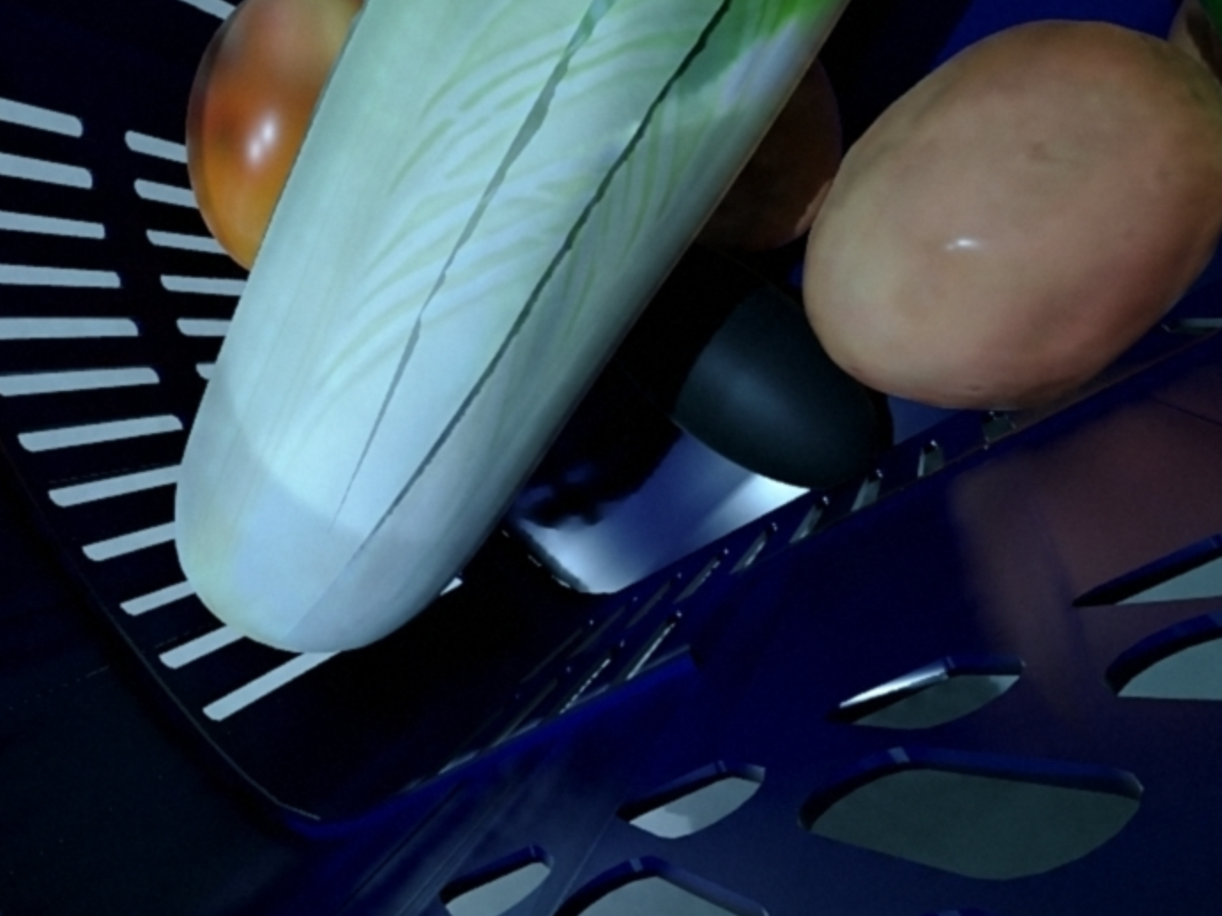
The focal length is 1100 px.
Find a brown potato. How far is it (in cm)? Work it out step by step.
Position in the image: (1060, 239)
Endpoints: (906, 92), (1136, 342)
Span in pixels = sqrt((1136 - 906)^2 + (342 - 92)^2) = 340 px
Real span ≈ 6.4 cm
Depth = focal length * real span / span in pixels = 1100 * 6.4 / 340 = 20.7 cm
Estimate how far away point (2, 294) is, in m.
0.26
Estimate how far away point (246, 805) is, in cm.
21.8
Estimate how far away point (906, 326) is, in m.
0.20
